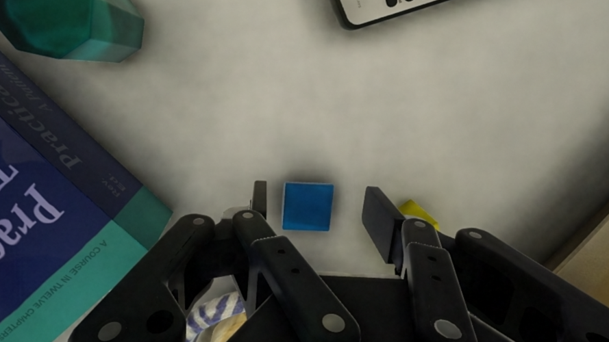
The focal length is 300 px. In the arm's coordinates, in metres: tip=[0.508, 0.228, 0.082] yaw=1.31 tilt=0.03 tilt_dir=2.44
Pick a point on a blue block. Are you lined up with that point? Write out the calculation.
Blue block: pixel (301, 206)
Where the gripper would land: (311, 191)
Gap right in the image ≈ -0.005 m
Gap up in the image ≈ -0.010 m
Image right, in the arm's axes = (cos(yaw), sin(yaw)) = (cos(1.31), sin(1.31)) = (0.258, 0.966)
Image up, in the arm's axes = (-sin(yaw), cos(yaw)) = (-0.966, 0.258)
Move = gap right * image right + gap up * image up = -0.005 * (0.258, 0.966) + (-0.010) * (-0.966, 0.258) = (0.008, -0.007) m
Goal = tip + move = (0.508, 0.228) + (0.008, -0.007) = (0.516, 0.221) m
Distance to move = sqrt(0.008^2 + (-0.007)^2) = 0.011 m
Lined up (within 0.02 m)? 0.011 < 0.02, so yes
